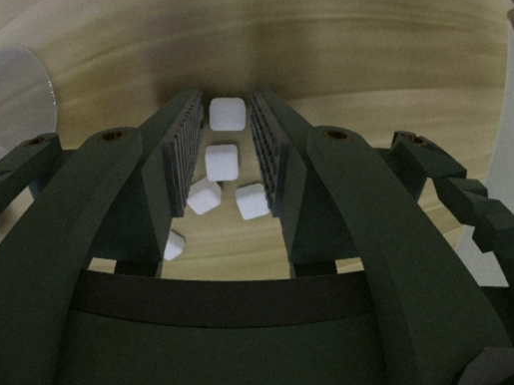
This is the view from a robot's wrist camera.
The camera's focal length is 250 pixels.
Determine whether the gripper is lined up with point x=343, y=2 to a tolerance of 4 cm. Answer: no
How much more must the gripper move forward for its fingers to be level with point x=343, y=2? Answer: approximately 0.7 cm
